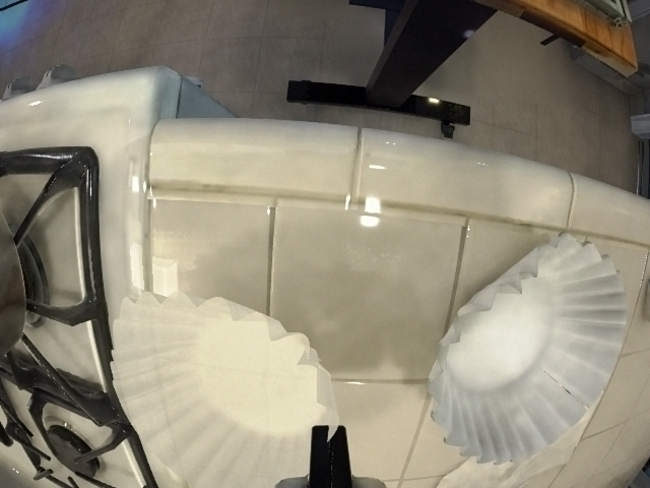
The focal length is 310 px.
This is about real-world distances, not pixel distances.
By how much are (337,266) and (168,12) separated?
139.2 cm

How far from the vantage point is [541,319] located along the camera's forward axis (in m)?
0.180

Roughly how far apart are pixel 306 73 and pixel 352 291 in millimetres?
1038

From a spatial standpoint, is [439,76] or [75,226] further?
[439,76]

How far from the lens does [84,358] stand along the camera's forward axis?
0.209 metres

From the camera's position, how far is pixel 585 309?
6.17 inches

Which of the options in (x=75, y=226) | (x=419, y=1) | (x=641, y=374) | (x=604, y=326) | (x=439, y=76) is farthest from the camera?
(x=439, y=76)

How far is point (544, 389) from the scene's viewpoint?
0.167 m

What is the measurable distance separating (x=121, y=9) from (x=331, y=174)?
1.557 meters

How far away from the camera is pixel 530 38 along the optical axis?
3.150 ft

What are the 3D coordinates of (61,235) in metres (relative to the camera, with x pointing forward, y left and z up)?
(0.188, 0.212, 0.007)

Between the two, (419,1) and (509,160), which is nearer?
(509,160)

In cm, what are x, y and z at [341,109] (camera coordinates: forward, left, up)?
(102.0, -5.9, 47.2)

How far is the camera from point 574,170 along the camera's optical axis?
106.5 centimetres

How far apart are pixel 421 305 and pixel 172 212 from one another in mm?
159

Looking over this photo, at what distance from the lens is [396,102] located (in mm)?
863

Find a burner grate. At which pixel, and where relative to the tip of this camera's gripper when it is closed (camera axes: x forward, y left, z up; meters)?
(101, 409), offset (0.076, 0.191, -0.057)

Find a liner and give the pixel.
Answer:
(255, 392)

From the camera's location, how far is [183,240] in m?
0.170
